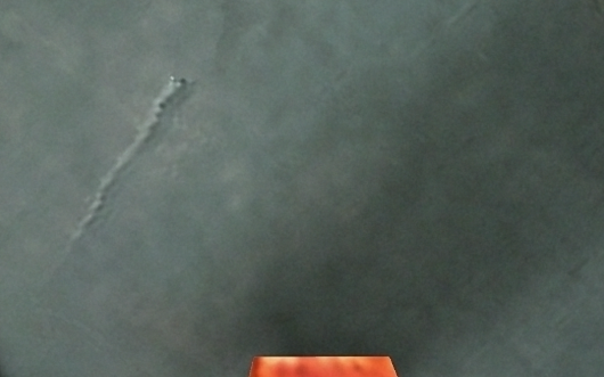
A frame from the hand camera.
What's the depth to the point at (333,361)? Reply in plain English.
I'd estimate 14.7 centimeters.
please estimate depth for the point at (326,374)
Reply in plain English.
I'd say 13.9 centimeters.
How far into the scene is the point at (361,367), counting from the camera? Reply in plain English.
Approximately 14.3 centimeters.
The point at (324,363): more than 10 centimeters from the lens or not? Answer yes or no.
yes
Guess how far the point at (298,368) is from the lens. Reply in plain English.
Estimated at 14.3 centimeters.
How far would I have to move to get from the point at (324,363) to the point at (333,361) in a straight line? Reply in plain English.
approx 0.4 centimeters
